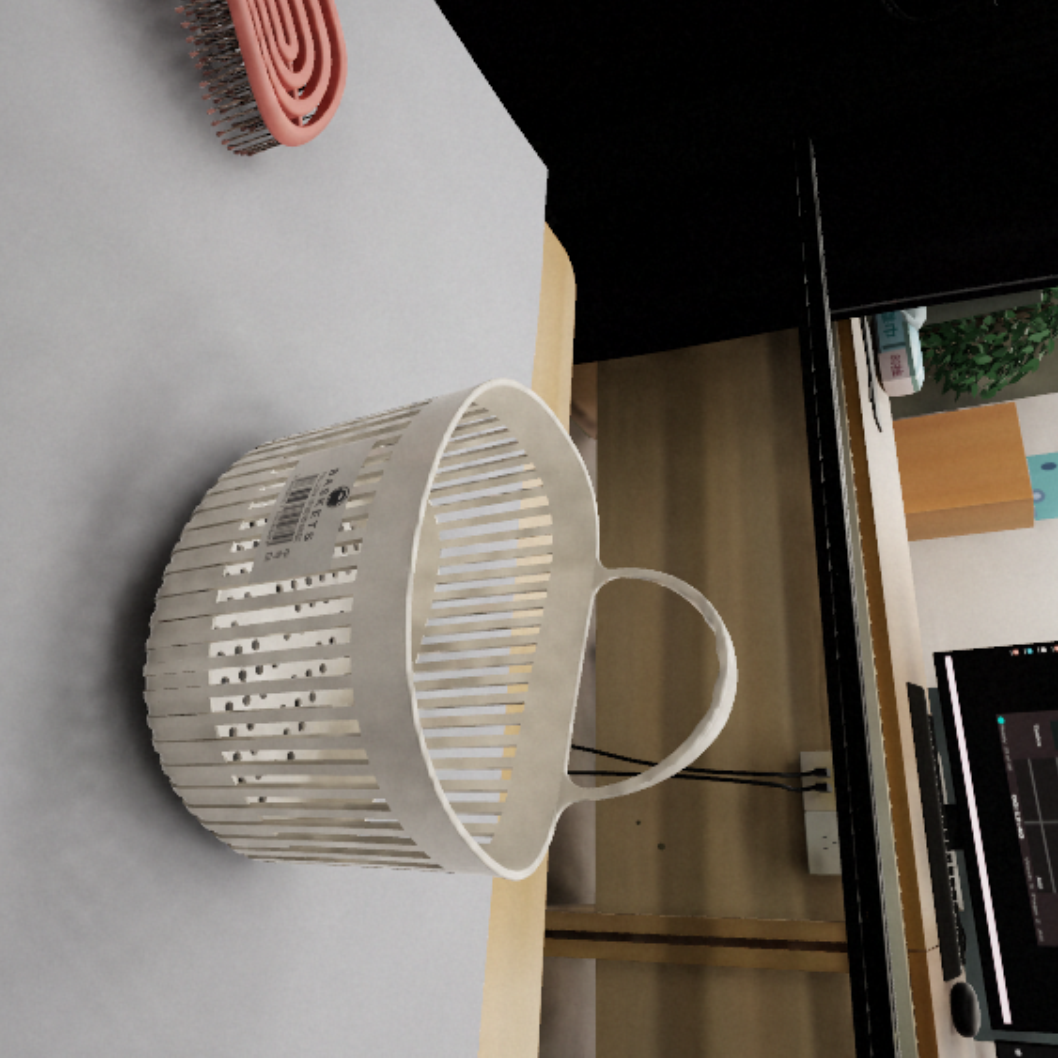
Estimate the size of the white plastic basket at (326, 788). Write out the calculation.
Physical size ≈ 17.6 cm
Edge pixels: (184, 806), (597, 518)
Apparent size = sqrt((597 - 184)^2 + (806 - 518)^2) = 504 px
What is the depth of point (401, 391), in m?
0.458
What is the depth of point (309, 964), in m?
0.342
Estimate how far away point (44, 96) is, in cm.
29.7
